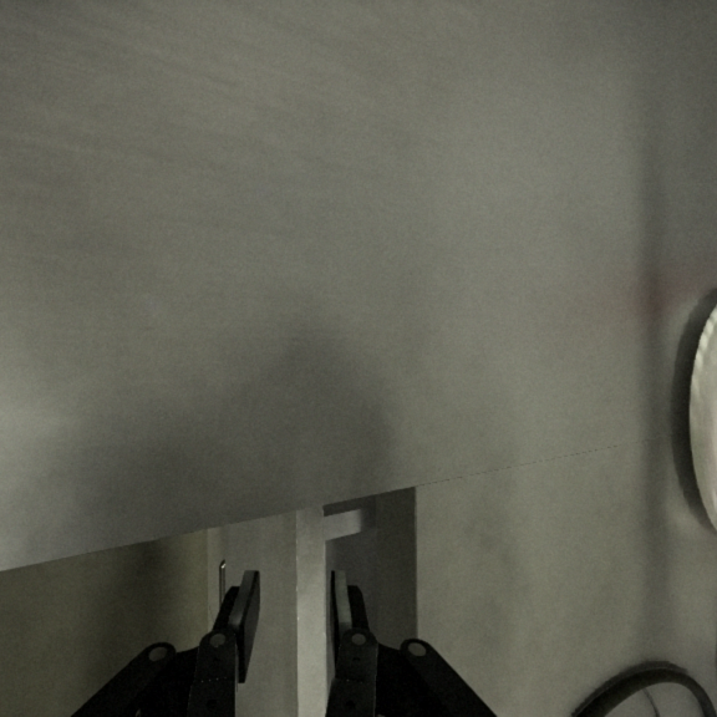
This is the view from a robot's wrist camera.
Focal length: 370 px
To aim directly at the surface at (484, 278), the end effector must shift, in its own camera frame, up.
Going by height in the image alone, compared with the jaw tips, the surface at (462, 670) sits lower.
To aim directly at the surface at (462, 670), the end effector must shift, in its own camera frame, down.
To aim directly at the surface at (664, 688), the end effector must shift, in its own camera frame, down.
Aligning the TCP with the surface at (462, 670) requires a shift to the right.
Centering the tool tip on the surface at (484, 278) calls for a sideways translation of 10.7 cm to the right.
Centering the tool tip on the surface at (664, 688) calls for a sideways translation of 29.2 cm to the right.
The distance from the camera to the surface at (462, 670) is 20.4 cm.
